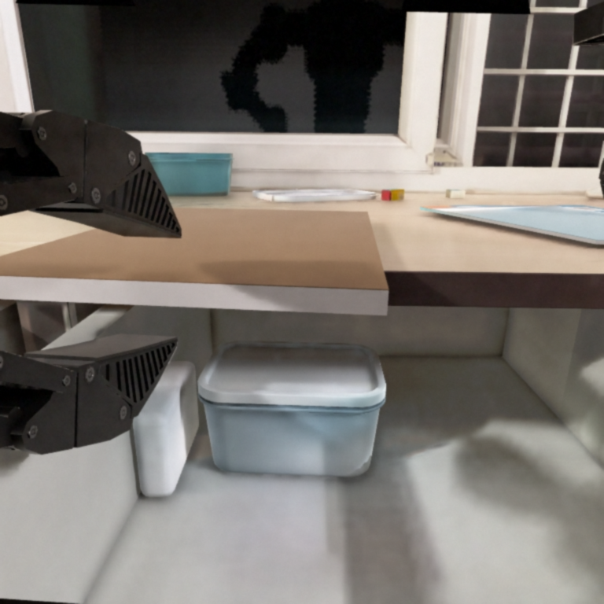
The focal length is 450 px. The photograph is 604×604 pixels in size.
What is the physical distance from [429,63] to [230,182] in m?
0.38

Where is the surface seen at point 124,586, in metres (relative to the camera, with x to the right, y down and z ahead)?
(-0.098, 0.157, 0.252)

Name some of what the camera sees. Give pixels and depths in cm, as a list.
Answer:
- light blue book (576, 221): 43.0 cm
- lidded blue tub (233, 427): 32.3 cm
- brown book (307, 278): 20.4 cm
- white rectangular lid (341, 196): 67.1 cm

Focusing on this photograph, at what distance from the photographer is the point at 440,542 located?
11.12 inches

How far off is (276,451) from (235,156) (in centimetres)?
60.4

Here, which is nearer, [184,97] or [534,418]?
[534,418]

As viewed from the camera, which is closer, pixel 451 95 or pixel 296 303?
pixel 296 303

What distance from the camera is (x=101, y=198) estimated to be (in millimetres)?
139

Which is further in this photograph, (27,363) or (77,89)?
(77,89)

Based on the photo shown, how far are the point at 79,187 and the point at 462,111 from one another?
831 mm

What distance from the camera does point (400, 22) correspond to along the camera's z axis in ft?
2.48

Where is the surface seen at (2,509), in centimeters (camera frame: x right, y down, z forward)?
(-11.6, 8.1, 17.7)

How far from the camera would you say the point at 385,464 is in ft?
1.16

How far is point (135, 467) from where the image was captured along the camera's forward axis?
0.31m

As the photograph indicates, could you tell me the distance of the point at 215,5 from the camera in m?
0.75

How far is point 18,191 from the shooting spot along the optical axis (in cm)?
10.3

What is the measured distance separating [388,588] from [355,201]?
0.52 m

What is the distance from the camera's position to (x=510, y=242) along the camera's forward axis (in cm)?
36.3
